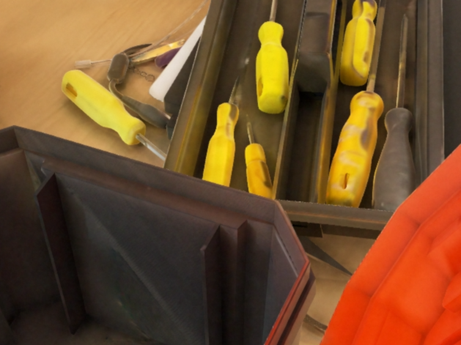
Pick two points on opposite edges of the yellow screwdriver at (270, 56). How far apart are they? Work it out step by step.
Real size ≈ 2.3 cm
Edges: (256, 56), (287, 56)
Size in the image = 287 - 256 = 31 px
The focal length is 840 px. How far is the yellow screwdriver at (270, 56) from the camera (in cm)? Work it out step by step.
Distance = focal length · real size / size in the image = 840 · 2.3 / 31 = 62.3 cm
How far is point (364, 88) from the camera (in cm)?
61.6
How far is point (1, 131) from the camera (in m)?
0.457
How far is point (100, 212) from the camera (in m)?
0.460
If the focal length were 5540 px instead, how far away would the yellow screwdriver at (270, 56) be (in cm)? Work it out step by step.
Distance = focal length · real size / size in the image = 5540 · 2.3 / 31 = 411.0 cm
